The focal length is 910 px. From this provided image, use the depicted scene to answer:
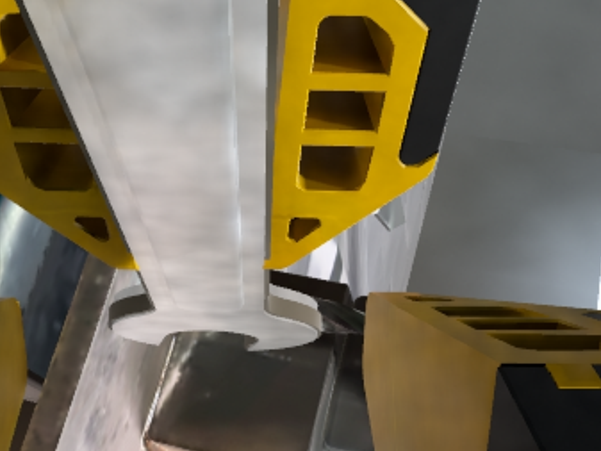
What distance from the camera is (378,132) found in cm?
13.8

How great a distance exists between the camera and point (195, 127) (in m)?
0.100

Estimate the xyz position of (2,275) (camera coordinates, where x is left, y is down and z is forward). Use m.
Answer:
(0.101, 0.017, 0.304)

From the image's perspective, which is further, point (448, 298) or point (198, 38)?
point (448, 298)

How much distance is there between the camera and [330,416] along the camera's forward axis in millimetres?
385

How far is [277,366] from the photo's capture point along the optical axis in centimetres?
37.3

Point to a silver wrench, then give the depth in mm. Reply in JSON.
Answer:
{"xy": [205, 54], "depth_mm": 83}

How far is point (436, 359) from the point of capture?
0.302 ft

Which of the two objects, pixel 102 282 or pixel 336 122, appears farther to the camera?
pixel 102 282

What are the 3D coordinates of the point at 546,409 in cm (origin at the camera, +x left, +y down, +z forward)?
(-1.8, 1.3, 6.7)

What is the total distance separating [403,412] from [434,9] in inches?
2.09

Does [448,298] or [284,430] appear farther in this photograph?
[284,430]

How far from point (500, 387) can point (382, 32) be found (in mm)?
78

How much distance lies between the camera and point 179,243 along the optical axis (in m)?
0.144

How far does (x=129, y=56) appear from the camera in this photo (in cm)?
8.4

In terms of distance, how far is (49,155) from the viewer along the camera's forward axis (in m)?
0.155

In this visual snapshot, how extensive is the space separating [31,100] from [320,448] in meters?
0.272
